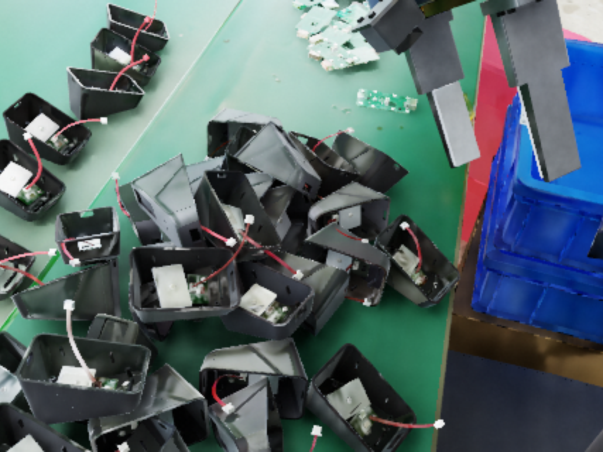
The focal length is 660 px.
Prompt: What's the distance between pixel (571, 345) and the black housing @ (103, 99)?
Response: About 718 mm.

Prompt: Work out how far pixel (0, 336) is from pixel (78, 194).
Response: Around 182 mm, point to point.

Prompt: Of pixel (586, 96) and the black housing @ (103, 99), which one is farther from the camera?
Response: Looks like pixel (586, 96).

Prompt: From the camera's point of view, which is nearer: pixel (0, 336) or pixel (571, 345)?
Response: Pixel (0, 336).

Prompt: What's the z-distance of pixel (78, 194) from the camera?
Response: Looks like 556 mm.

